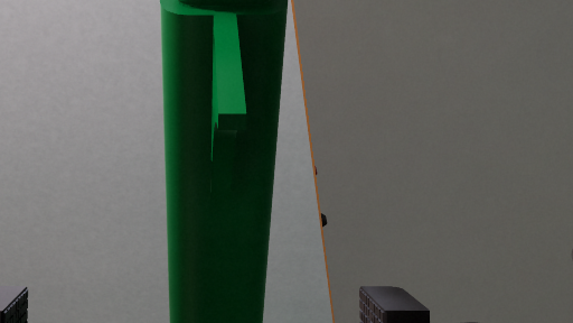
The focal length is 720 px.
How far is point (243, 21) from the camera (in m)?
0.127
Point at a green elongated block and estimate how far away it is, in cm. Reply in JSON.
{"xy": [205, 111], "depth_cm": 13.8}
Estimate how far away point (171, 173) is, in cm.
14.8
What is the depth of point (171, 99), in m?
0.138
